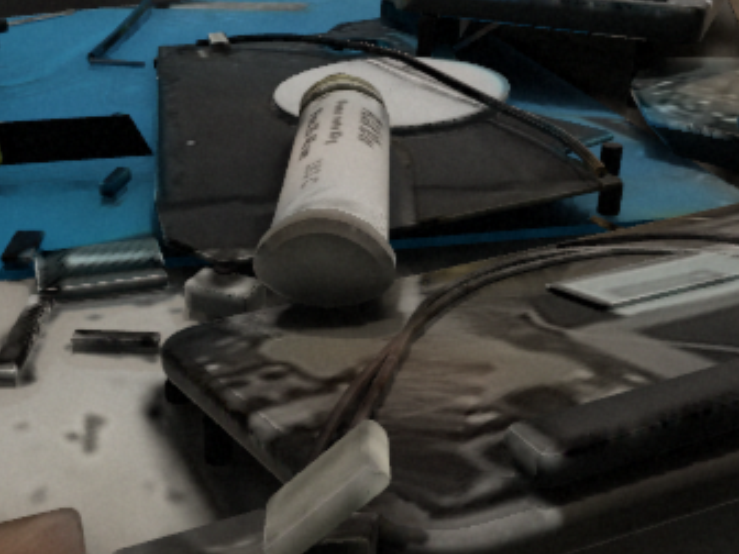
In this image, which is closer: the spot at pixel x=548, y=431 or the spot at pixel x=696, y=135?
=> the spot at pixel x=548, y=431
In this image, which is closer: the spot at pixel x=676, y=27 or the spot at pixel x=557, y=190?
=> the spot at pixel x=557, y=190
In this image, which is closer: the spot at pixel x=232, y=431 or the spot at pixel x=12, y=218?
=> the spot at pixel x=232, y=431
